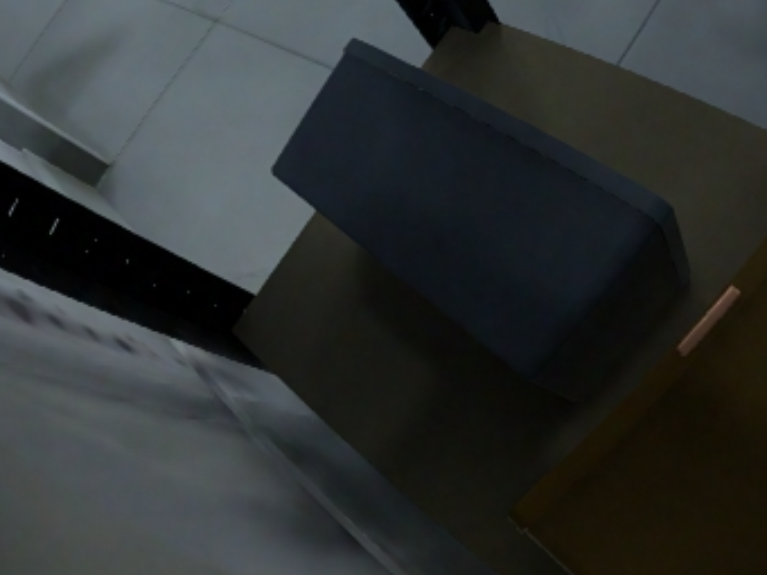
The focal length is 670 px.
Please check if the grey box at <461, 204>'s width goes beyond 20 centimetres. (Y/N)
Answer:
N.
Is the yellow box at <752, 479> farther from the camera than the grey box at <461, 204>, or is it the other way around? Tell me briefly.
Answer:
Probably the grey box.
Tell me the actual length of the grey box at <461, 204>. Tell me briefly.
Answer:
Maybe 22.2 centimetres.
